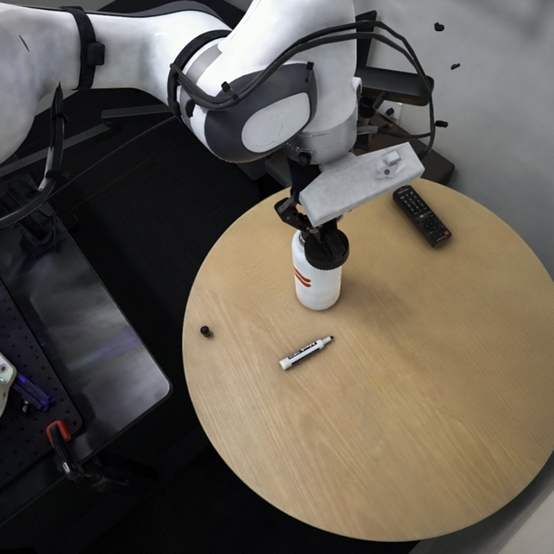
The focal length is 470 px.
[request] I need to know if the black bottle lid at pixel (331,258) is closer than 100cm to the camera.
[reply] yes
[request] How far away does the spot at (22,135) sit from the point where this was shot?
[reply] Its depth is about 31.9cm.
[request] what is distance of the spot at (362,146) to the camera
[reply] The camera is 75.6cm from the spot at (362,146).
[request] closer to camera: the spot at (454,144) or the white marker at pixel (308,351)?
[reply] The white marker at pixel (308,351) is the nearer one.
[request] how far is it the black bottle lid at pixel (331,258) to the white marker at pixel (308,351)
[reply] Around 27.6cm, point to point.
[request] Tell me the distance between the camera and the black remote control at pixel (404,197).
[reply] Depth: 103.3cm.
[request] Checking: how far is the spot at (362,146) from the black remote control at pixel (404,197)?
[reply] Roughly 31.4cm in a straight line.
